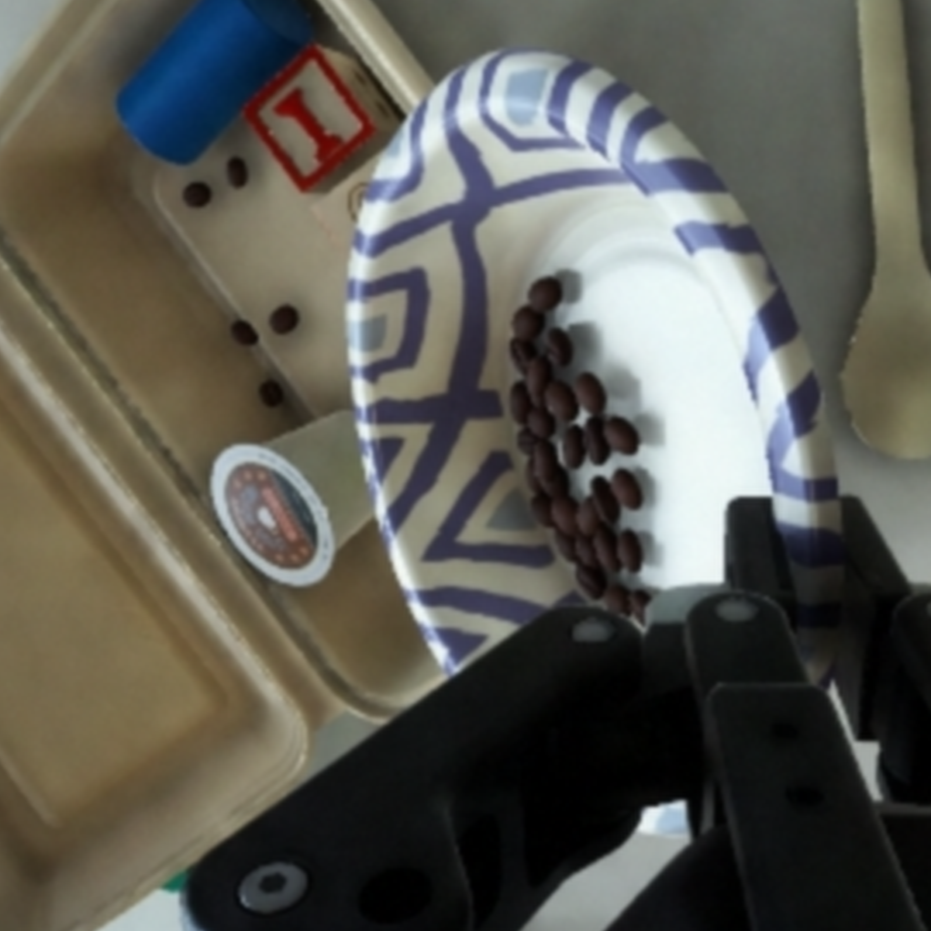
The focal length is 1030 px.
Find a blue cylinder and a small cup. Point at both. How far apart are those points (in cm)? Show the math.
Blue cylinder: pixel (253, 49), depth ~ 29.9 cm
Small cup: pixel (301, 487), depth ~ 31.2 cm
Gap across the image ~ 12.8 cm
Depth gap = 31.2 - 29.9 = 1.3 cm
Distance = sqrt(gap across the image**2 + depth gap**2) = sqrt(12.8**2 + 1.3**2) = 12.9 cm
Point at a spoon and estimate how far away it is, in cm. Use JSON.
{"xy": [905, 322], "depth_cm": 29.0}
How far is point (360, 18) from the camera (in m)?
0.266
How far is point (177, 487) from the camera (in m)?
0.342
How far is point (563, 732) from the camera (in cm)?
11.5
